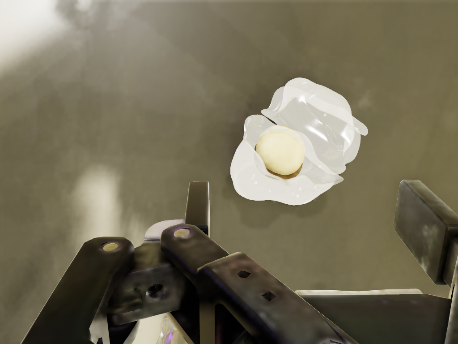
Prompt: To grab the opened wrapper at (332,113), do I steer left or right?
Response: right

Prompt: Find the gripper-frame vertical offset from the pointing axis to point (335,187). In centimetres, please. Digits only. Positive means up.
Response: -1.5

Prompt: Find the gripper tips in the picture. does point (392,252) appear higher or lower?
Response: Lower.

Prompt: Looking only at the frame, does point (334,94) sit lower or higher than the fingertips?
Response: Higher.

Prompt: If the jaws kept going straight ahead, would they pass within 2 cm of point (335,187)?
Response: Nope.

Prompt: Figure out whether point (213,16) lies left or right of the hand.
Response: left

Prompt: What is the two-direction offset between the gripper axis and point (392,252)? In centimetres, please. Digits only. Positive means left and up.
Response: [-6.2, -5.4]

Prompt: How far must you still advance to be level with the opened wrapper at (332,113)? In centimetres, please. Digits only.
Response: 2.7

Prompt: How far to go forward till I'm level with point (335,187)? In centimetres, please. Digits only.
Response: 4.2

